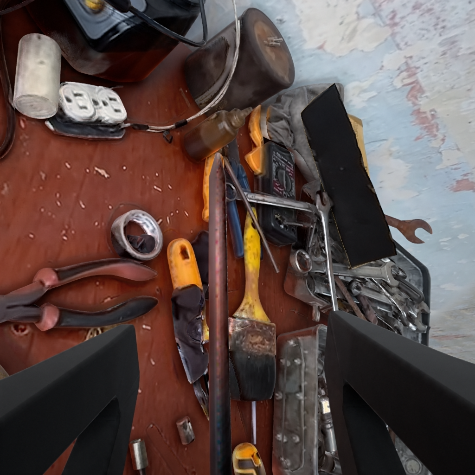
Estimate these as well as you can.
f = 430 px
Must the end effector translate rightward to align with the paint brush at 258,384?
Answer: Yes.
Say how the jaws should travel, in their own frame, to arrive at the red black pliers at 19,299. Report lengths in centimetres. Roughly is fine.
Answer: 14 cm left, then 9 cm down, then 17 cm forward.
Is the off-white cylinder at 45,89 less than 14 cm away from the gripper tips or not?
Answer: No.
